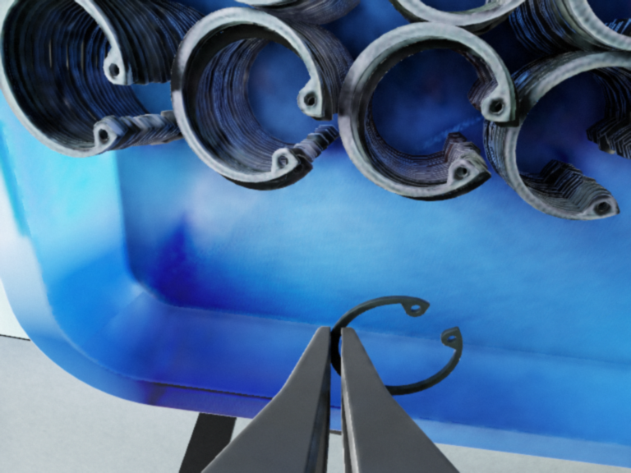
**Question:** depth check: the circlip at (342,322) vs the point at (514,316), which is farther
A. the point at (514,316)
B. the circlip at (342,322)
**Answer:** A

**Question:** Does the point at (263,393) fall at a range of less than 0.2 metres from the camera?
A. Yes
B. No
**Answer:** A

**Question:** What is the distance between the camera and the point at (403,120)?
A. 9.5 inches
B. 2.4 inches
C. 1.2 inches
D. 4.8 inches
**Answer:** D

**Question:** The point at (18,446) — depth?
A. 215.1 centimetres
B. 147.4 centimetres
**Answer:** B

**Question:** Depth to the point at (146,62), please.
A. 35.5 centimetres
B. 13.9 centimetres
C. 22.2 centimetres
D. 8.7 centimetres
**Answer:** D

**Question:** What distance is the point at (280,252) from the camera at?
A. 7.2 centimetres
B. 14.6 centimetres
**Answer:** B

